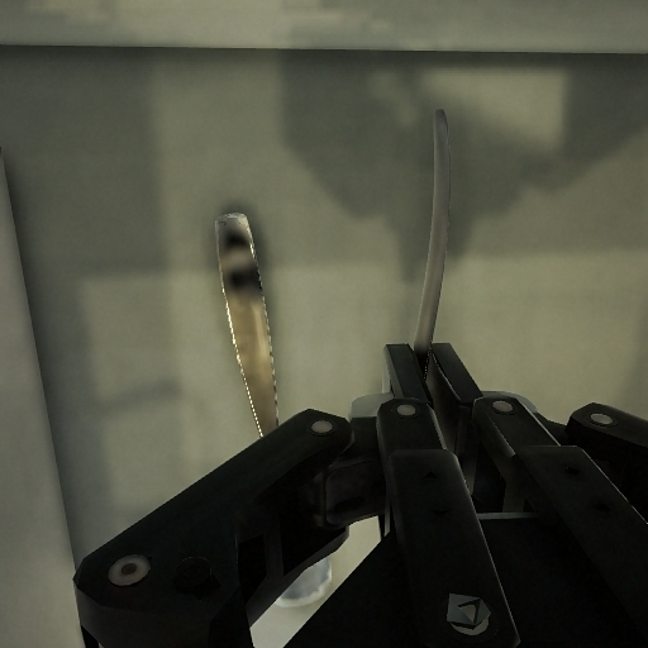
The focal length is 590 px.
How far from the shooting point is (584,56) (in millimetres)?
191

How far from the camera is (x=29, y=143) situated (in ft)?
0.56

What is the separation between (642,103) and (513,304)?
0.263 ft

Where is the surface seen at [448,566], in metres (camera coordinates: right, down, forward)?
(0.016, 0.032, 0.077)

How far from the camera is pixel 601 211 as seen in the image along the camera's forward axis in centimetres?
21.0

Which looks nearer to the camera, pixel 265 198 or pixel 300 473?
pixel 300 473

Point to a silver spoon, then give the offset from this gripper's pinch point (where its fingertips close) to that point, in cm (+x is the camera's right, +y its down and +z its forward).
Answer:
[238,280], offset (-5.4, -2.8, 1.6)

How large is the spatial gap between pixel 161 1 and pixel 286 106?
0.244 feet

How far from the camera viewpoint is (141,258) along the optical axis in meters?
0.19

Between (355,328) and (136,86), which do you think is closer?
(136,86)

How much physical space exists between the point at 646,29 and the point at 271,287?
0.13 m

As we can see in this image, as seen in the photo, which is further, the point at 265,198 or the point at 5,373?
the point at 265,198

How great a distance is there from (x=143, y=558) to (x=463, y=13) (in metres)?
0.12

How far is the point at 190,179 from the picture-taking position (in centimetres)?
18.1

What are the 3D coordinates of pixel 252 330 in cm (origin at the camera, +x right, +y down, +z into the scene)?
(-2.4, 0.2, 19.4)

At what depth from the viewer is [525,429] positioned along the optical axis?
0.12 meters

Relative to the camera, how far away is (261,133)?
0.18 m

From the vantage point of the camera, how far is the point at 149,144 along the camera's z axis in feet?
0.58
